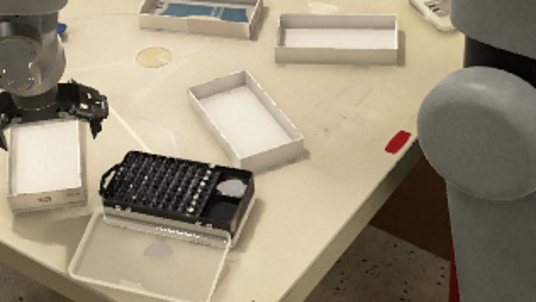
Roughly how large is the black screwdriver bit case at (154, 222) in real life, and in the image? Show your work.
Real span ~ 16.5 cm
Edges: (95, 209), (235, 241)
Span in the image = sqrt((235 - 95)**2 + (241 - 209)**2) = 144 px
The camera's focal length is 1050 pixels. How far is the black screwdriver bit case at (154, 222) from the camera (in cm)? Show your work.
Depth = focal length * real span / span in the image = 1050 * 16.5 / 144 = 120.3 cm
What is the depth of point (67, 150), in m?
1.338
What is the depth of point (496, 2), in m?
0.999
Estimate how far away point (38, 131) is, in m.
1.375
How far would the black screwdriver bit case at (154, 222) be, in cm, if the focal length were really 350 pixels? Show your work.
Depth = focal length * real span / span in the image = 350 * 16.5 / 144 = 40.1 cm
